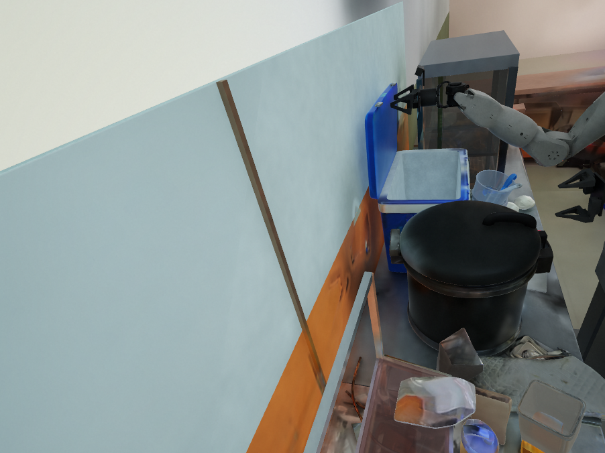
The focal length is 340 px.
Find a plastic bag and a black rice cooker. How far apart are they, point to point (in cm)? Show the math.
Plastic bag: pixel (435, 406), depth ~ 71.4 cm
Black rice cooker: pixel (444, 264), depth ~ 89.3 cm
Difference across the image ~ 30.4 cm
Depth difference = 89.3 - 71.4 = 17.9 cm
Distance = sqrt(difference across the image**2 + depth difference**2) = sqrt(30.4**2 + 17.9**2) = 35.3 cm
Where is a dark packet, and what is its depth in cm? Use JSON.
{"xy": [449, 360], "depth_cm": 91.9}
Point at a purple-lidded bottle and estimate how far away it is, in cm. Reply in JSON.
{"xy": [485, 447], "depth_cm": 67.0}
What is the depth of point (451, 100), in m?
1.169
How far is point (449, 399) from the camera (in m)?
0.725
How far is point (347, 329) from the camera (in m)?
0.564
